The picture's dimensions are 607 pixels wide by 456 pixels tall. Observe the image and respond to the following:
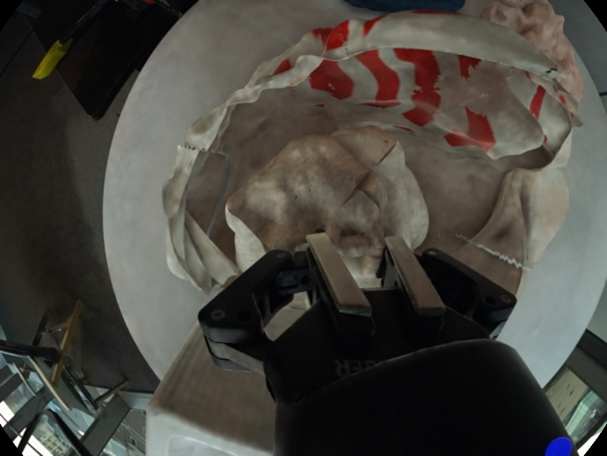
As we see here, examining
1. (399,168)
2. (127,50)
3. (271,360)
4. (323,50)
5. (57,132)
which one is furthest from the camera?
(57,132)

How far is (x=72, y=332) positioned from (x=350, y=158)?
1825mm

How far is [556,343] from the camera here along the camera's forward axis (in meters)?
0.289

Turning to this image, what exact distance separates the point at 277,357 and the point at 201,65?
0.282 meters

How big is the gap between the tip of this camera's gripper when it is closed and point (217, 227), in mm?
130

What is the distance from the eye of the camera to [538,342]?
0.285m

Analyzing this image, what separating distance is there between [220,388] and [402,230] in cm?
16.5

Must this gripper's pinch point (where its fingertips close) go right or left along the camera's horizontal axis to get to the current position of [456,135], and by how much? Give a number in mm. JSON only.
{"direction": "right", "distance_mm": 114}

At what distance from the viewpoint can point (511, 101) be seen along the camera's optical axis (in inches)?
3.38

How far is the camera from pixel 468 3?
18.3 cm

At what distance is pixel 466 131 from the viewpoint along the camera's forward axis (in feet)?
0.440

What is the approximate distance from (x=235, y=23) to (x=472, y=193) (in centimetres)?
31.4

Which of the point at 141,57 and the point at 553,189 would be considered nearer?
the point at 553,189

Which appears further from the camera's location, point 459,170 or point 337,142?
point 459,170

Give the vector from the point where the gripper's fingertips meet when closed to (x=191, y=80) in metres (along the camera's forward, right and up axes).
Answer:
(0.047, -0.150, 0.165)

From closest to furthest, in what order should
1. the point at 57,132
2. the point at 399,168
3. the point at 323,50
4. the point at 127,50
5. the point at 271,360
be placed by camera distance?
the point at 271,360 → the point at 323,50 → the point at 399,168 → the point at 127,50 → the point at 57,132

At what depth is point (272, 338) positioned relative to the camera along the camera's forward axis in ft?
0.668

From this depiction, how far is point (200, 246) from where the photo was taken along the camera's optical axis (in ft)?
0.566

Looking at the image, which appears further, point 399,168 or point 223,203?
point 223,203

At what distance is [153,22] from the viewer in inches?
7.96

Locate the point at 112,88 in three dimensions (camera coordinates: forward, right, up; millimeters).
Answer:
(221, -249, 183)

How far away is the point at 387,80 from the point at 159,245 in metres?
0.287

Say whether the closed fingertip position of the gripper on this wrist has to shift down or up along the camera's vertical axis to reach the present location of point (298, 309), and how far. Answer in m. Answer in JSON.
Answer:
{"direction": "down", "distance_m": 0.061}

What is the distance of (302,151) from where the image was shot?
0.149 metres

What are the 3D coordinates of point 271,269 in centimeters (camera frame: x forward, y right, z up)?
(10.7, -1.4, -1.8)

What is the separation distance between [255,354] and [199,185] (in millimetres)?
158

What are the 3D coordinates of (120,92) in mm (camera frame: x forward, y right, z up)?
(881, -924, 682)
